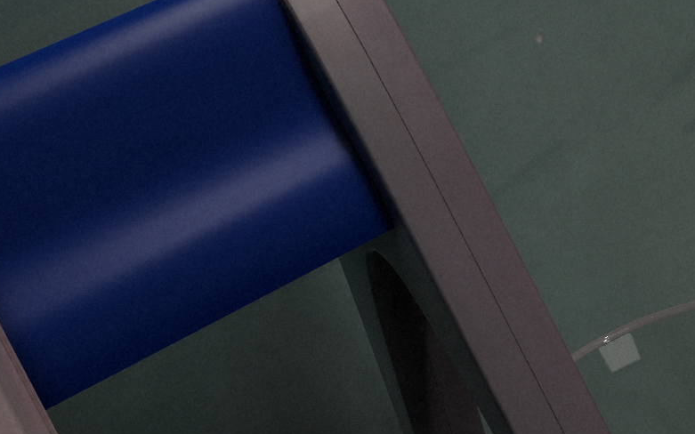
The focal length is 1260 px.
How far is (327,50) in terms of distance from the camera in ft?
0.912

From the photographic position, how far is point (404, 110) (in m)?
0.279

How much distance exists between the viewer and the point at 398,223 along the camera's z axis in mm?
280

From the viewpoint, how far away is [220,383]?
388mm

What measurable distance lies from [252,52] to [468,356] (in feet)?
0.272

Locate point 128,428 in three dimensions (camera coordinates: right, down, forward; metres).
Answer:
(-0.065, 0.063, 0.380)

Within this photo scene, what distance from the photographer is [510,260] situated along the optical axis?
28.1 centimetres

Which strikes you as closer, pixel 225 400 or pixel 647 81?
pixel 225 400

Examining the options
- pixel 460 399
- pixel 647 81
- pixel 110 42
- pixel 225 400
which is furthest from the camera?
pixel 647 81

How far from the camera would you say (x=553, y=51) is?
413mm

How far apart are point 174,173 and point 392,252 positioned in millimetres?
55

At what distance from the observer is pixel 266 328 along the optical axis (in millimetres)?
391

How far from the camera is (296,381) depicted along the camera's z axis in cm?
39.6

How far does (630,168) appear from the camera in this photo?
428mm

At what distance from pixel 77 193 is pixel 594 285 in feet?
0.705

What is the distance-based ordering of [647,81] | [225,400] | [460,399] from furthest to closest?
[647,81] → [225,400] → [460,399]

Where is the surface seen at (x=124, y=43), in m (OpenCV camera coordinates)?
(-0.048, -0.037, 0.275)

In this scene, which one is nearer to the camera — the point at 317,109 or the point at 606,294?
the point at 317,109

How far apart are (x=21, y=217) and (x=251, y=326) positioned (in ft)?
0.435

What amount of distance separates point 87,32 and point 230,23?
0.031 metres

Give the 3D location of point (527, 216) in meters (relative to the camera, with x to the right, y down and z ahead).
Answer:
(0.060, 0.000, 0.417)

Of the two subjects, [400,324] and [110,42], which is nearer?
[110,42]

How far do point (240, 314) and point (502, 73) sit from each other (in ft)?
0.377
